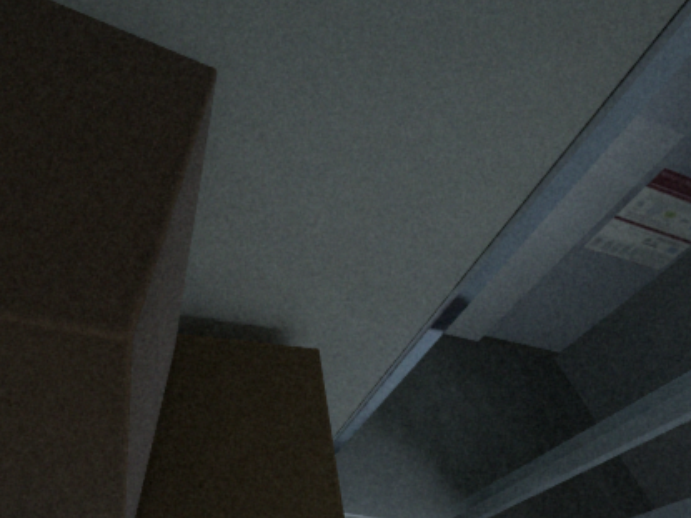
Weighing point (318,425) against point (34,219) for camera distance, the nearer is point (34,219).
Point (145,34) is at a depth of 35.2 cm.
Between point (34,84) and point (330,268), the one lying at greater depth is point (330,268).
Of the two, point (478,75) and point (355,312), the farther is point (355,312).
